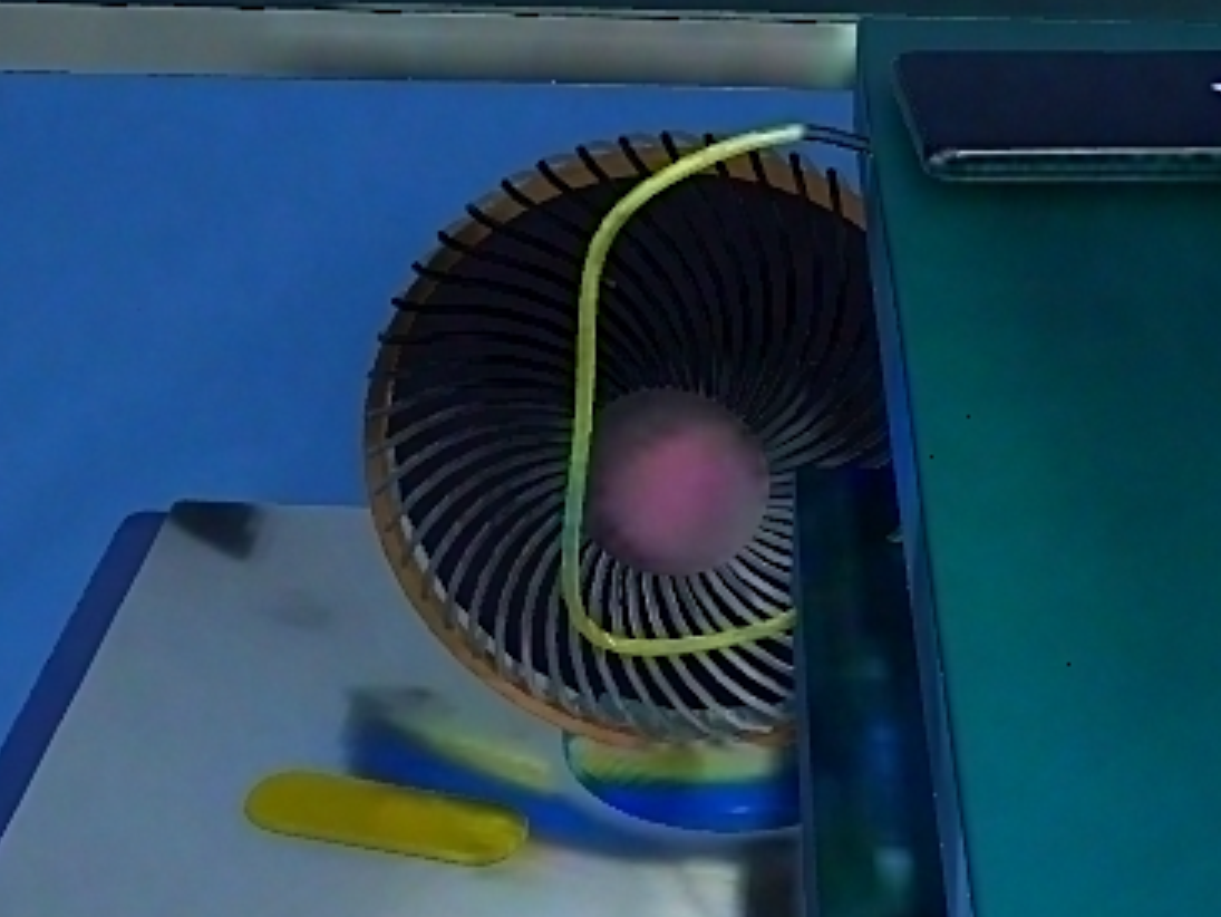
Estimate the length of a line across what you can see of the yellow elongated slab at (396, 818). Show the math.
Real span ≈ 10.4 cm
Edges: (247, 794), (525, 840)
Span in pixels = sqrt((525 - 247)^2 + (840 - 794)^2) = 282 px
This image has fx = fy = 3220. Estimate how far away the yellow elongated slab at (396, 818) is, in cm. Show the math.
Depth = focal length * real span / span in pixels = 3220 * 10.4 / 282 = 118.8 cm
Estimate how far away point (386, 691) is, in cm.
124.0
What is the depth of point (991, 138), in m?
0.748
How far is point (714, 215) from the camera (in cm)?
108.9
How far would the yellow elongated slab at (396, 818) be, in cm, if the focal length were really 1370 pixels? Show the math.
Depth = focal length * real span / span in pixels = 1370 * 10.4 / 282 = 50.5 cm
